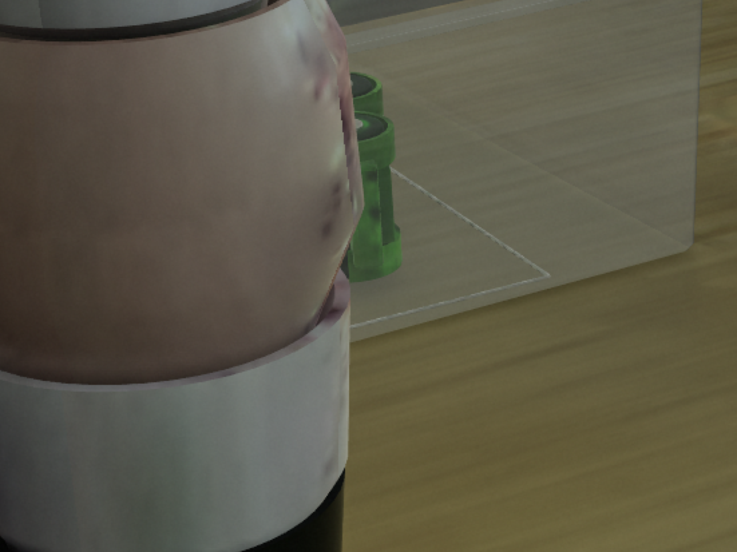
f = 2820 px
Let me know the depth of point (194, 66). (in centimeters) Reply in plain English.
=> The z-distance from the camera to point (194, 66) is 48.9 cm.
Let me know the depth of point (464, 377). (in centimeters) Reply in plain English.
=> The z-distance from the camera to point (464, 377) is 89.0 cm.
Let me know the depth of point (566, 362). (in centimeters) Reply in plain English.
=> The z-distance from the camera to point (566, 362) is 89.6 cm.
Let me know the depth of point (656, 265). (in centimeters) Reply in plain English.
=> The z-distance from the camera to point (656, 265) is 96.6 cm.
